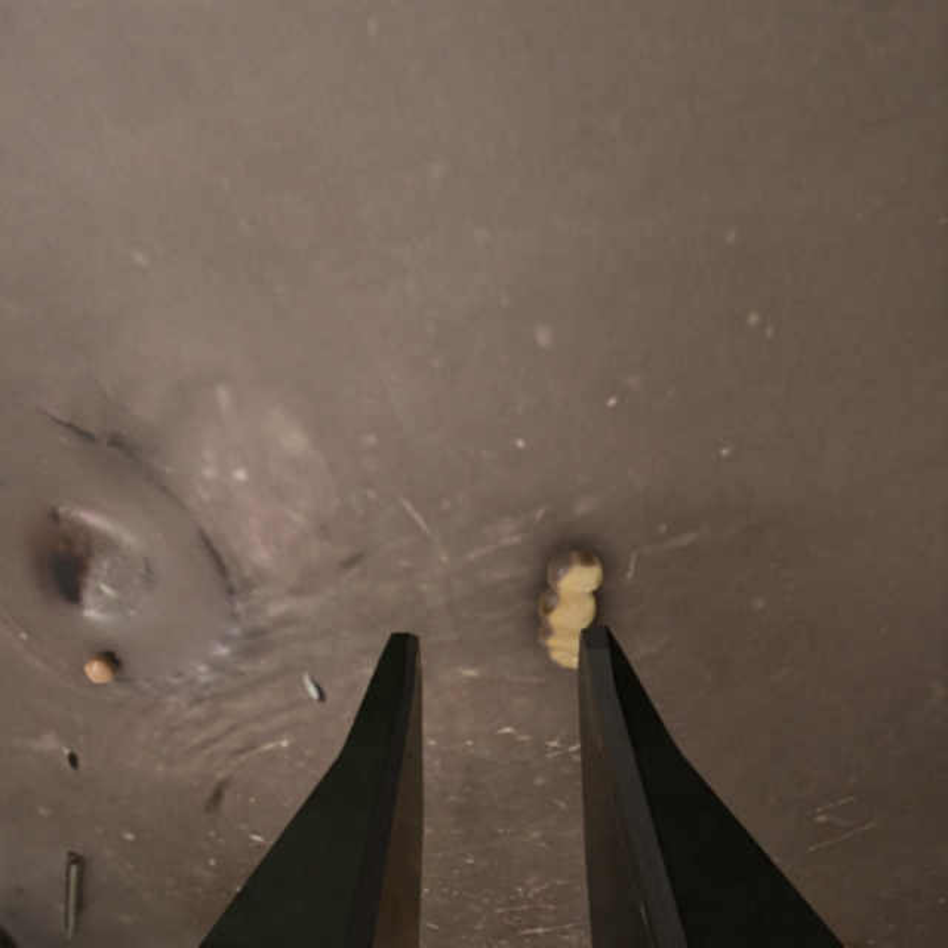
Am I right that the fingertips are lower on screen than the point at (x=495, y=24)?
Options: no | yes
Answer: yes
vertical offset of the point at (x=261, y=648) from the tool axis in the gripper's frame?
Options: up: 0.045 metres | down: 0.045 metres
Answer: down: 0.045 metres
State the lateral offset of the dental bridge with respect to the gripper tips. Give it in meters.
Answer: Right: 0.017 metres.
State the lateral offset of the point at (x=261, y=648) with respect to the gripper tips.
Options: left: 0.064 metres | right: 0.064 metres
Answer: left: 0.064 metres
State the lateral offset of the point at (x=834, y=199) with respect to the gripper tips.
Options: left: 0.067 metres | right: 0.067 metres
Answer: right: 0.067 metres
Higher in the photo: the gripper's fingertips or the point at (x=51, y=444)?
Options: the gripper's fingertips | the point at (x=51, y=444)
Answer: the point at (x=51, y=444)
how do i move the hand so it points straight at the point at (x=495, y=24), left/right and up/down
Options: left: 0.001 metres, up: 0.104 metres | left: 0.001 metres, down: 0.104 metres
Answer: left: 0.001 metres, up: 0.104 metres
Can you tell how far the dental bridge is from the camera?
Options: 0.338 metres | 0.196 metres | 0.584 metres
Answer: 0.196 metres
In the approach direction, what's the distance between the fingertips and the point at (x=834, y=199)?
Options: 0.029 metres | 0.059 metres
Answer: 0.059 metres
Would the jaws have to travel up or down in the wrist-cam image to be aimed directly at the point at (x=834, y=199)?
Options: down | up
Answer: up
